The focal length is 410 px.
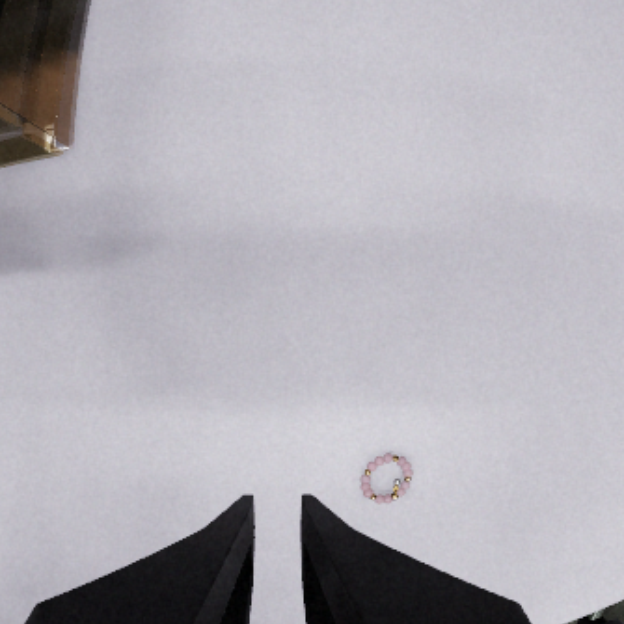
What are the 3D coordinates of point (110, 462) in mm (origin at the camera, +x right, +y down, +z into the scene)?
(-98, 73, 175)

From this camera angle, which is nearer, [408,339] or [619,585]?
[408,339]

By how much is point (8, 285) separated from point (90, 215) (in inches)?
2.26

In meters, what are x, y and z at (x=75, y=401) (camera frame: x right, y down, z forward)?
(-0.113, 0.042, 0.171)

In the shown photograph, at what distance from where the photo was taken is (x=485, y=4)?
0.175m

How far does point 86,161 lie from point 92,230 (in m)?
0.034

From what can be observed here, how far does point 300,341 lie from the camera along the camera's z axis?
0.178m

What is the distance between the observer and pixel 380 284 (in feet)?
0.590

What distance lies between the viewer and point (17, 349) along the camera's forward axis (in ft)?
0.549

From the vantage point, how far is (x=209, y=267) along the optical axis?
173 mm

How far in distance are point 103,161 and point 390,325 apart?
152mm

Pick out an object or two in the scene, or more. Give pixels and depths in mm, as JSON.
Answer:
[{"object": "pink beaded ring", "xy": [367, 492], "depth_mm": 181}]

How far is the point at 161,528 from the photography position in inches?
7.04

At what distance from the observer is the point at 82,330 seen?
170 mm

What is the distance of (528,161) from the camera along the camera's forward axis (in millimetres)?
182

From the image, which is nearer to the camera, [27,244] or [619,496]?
[27,244]

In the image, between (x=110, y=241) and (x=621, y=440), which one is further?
(x=621, y=440)

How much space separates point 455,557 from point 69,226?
10.42 inches
